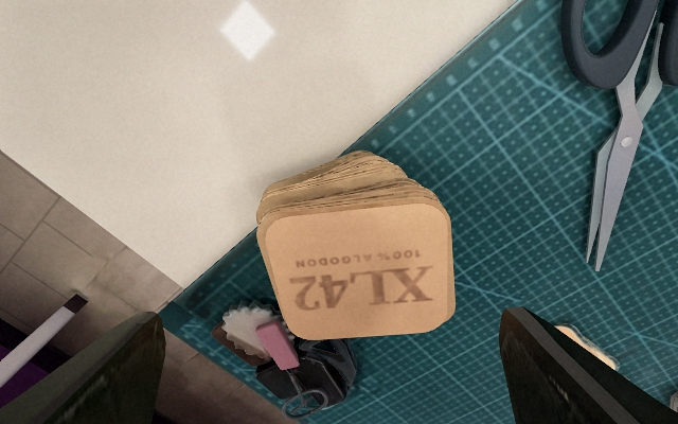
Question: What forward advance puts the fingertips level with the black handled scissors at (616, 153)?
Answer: 0.08 meters forward.

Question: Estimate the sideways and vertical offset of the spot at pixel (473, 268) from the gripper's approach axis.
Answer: 0.07 meters right; 0.02 meters down.

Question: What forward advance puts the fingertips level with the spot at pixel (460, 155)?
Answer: 0.09 meters forward.

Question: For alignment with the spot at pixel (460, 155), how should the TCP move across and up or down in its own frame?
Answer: 0.06 meters right; 0.04 meters up.

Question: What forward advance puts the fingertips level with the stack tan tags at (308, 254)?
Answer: 0.04 meters forward.

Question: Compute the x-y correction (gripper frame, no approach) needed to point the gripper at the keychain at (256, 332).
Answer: 0.04 meters left; 0.06 meters down.

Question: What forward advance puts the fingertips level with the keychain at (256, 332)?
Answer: 0.09 meters forward.

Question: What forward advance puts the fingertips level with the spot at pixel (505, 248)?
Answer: 0.10 meters forward.

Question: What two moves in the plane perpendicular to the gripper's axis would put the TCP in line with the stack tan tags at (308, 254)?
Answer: 0.01 meters left; 0.01 meters up.

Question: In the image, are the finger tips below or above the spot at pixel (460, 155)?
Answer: Below.

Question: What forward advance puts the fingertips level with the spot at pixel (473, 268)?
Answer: 0.10 meters forward.

